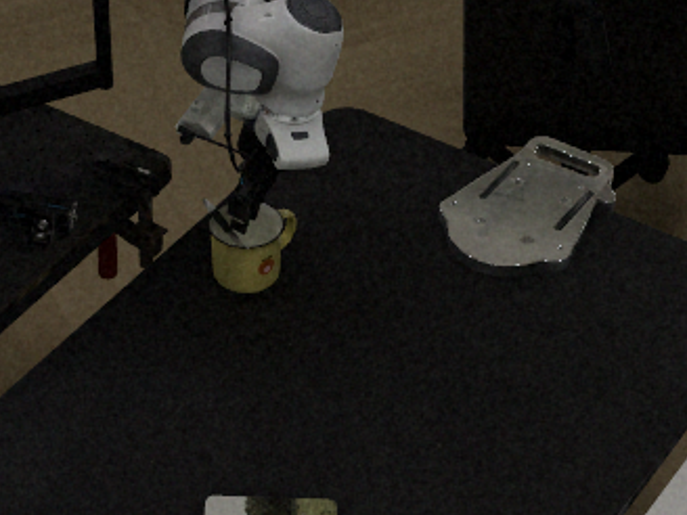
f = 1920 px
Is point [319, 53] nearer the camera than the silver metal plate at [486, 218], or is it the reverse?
Point [319, 53].
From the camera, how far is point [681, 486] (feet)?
About 7.4 feet.
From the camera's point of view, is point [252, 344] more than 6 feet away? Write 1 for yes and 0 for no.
1
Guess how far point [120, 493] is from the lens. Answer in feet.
About 7.2 feet.
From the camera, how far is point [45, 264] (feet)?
About 7.8 feet.
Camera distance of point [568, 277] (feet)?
About 8.2 feet.
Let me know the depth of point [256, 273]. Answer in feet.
About 8.0 feet.
